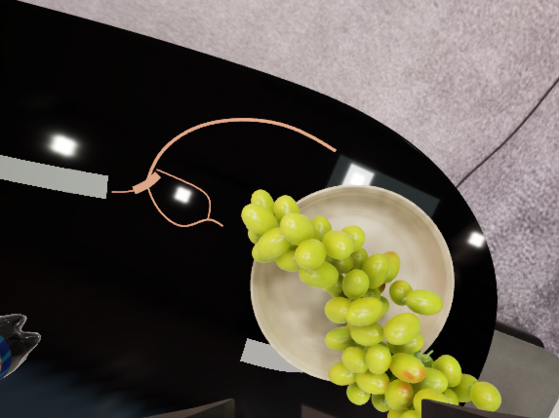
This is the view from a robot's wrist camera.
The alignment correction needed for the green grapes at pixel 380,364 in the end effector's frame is 0.045m right and 0.013m down.
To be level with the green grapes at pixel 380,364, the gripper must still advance 0.089m.
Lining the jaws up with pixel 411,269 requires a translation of 0.098m right and 0.052m up.
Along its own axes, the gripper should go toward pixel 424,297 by 0.081m right and 0.038m up.
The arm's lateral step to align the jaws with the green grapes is 0.045m right.
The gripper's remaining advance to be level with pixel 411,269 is 0.180m.
